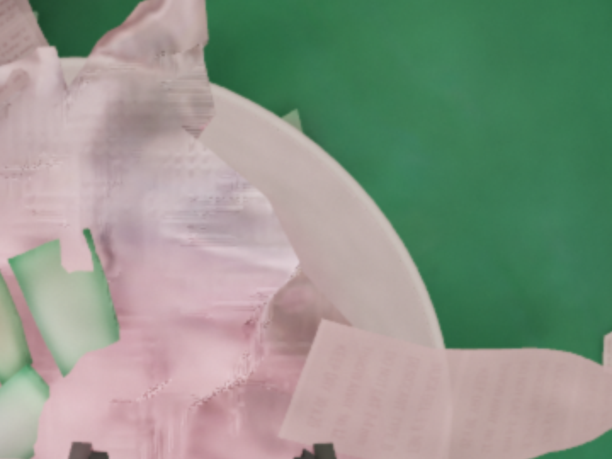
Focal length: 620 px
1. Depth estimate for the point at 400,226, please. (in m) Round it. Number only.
0.23
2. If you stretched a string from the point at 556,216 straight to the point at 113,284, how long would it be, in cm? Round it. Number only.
17
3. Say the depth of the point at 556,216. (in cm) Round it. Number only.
23
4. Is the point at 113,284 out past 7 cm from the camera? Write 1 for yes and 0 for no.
1
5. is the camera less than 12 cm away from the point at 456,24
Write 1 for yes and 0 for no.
0
